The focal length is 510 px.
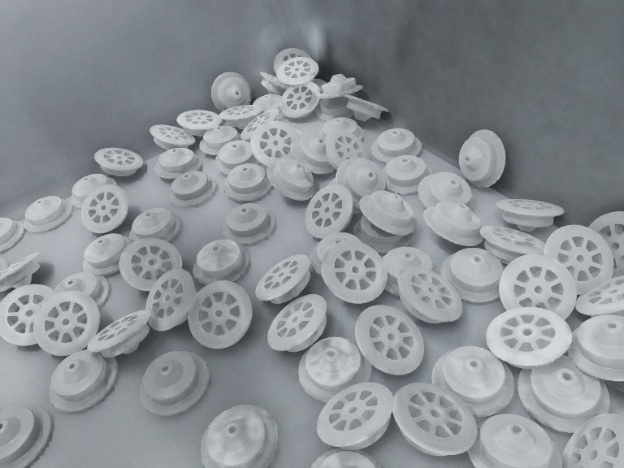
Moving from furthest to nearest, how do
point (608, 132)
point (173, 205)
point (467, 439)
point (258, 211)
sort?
1. point (173, 205)
2. point (258, 211)
3. point (608, 132)
4. point (467, 439)

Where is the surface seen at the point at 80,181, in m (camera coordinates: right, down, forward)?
(-0.139, -0.032, 0.309)

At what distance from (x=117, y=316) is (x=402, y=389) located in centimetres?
13.5

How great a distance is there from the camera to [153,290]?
9.06 inches

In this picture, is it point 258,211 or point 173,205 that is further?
point 173,205

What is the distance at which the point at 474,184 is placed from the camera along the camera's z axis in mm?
261

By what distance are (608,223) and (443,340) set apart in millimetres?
83

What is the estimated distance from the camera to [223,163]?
30.0 centimetres

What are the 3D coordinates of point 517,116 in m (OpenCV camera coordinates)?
(0.093, -0.053, 0.232)

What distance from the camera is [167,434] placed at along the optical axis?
0.623ft

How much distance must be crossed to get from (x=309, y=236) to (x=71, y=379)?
0.12 meters

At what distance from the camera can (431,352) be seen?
7.79 inches

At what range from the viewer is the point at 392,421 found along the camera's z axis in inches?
7.11

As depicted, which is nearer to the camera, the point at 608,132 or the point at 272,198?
the point at 608,132

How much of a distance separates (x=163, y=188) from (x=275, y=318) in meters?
0.13

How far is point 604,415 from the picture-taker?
156 mm

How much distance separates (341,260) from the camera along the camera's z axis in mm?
213
